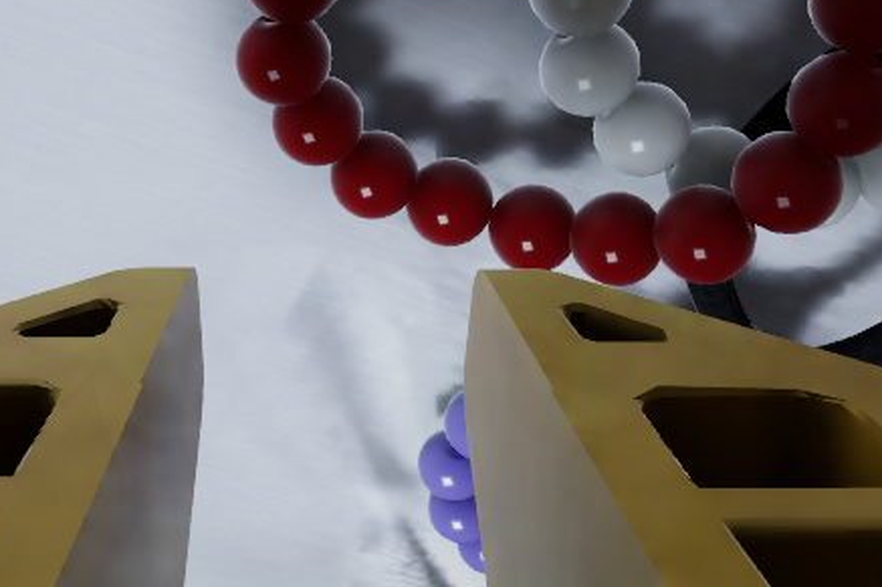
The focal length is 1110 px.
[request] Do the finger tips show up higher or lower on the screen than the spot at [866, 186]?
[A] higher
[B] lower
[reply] [B] lower
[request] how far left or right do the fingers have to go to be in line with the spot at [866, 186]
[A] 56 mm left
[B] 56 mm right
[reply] [B] 56 mm right
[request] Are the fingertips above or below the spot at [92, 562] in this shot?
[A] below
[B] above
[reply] [B] above
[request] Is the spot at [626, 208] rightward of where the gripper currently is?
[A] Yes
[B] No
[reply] [A] Yes
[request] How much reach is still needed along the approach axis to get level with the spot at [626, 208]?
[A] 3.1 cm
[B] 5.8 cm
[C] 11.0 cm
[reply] [A] 3.1 cm
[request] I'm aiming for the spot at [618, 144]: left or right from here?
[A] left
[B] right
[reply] [B] right
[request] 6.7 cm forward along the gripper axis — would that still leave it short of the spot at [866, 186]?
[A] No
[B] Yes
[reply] [A] No
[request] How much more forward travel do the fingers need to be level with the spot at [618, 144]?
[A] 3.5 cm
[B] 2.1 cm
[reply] [A] 3.5 cm
